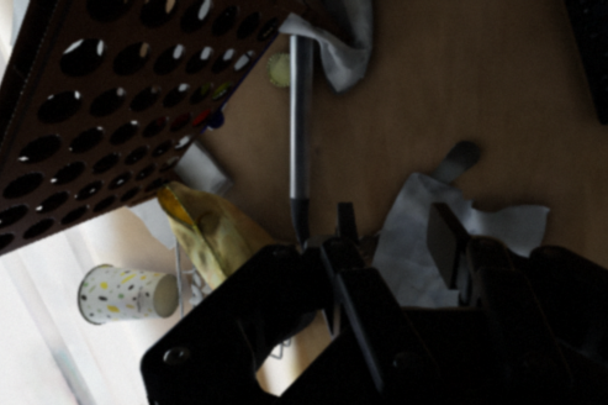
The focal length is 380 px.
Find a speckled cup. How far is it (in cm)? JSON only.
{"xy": [154, 293], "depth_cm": 51.4}
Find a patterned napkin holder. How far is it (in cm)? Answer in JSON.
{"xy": [195, 299], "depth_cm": 50.4}
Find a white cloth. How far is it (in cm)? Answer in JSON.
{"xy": [345, 61], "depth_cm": 34.6}
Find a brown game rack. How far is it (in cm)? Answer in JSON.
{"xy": [64, 124], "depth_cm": 22.2}
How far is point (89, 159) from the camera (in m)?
0.274
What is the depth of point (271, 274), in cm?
11.0
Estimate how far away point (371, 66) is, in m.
0.360
